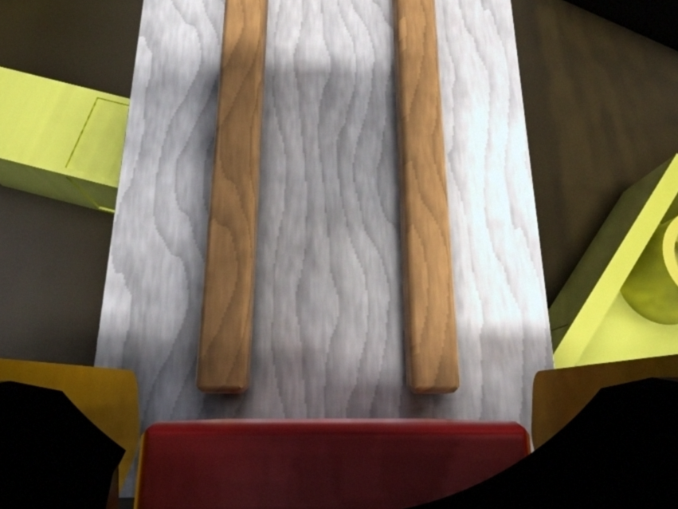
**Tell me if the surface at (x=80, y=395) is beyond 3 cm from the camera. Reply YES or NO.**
YES

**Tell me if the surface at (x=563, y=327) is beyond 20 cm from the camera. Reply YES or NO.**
NO

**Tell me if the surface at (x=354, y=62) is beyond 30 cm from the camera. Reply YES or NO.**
NO

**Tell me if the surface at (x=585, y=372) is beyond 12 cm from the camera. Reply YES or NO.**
NO

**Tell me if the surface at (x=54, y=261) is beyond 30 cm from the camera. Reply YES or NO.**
NO

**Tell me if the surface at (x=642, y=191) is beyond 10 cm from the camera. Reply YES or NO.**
YES

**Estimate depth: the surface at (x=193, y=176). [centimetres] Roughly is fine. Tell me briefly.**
Close to 12 cm.

